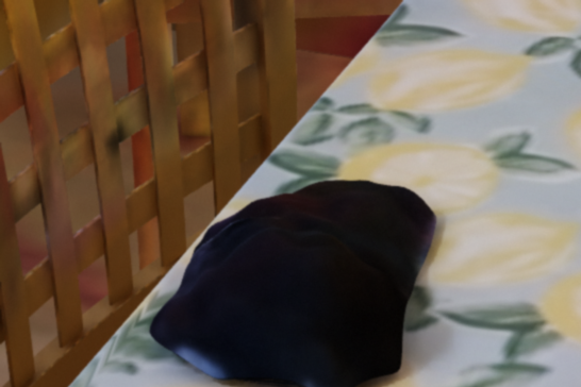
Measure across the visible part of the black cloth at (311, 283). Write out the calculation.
Physical size ≈ 9.7 cm
Edges: (192, 253), (406, 307)
Apparent size = √((406 − 192)² + (307 − 253)²) = 221 px
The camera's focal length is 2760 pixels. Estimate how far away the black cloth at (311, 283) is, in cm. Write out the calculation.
Depth = focal length × physical size / apparent size = 2760 × 9.7 / 221 = 121.1 cm
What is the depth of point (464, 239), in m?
1.261
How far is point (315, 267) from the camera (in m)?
1.143
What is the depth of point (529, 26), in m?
1.464
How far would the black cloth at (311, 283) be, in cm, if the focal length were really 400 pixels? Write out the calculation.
Depth = focal length × physical size / apparent size = 400 × 9.7 / 221 = 17.6 cm
